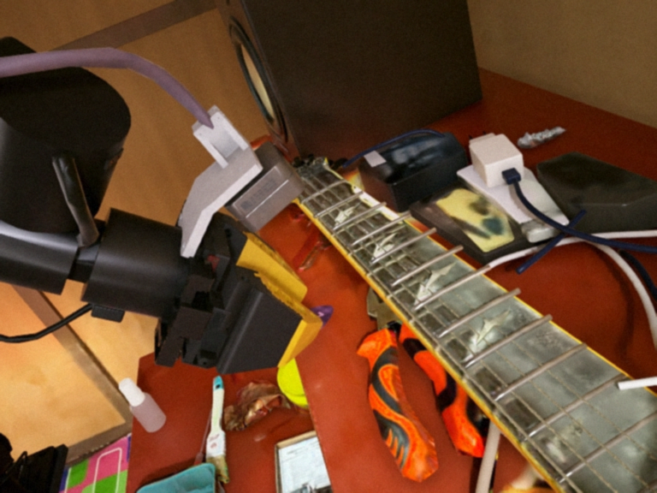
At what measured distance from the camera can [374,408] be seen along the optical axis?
0.932ft

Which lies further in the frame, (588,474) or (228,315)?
(228,315)

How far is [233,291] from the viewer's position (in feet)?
0.95

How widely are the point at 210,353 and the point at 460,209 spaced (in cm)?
22.3

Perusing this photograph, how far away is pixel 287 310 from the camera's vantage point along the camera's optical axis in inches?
11.78

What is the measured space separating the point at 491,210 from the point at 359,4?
0.25 meters

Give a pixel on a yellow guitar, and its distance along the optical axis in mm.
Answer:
(548,406), 199 mm

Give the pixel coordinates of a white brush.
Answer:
[217,458]

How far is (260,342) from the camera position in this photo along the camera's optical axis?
11.96 inches

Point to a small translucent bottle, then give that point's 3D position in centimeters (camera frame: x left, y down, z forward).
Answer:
(152, 418), at (23.9, 23.4, 70.5)

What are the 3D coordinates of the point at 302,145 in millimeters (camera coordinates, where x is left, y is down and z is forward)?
(27, -105, 544)

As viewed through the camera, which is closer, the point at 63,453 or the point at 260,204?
the point at 260,204

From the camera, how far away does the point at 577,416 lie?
19.3cm

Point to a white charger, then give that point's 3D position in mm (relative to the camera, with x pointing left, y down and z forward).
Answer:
(501,150), at (-136, -75, 406)

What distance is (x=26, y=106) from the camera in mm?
212

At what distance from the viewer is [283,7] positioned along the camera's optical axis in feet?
1.57

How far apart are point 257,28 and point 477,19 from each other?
37.4 cm

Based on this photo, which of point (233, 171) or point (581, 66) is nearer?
point (233, 171)

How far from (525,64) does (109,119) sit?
22.12 inches

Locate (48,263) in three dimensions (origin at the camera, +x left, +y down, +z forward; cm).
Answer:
(14.5, 0.9, 26.8)

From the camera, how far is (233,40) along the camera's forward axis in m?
0.57

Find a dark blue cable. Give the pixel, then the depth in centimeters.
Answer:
(511, 175), 38.7 centimeters
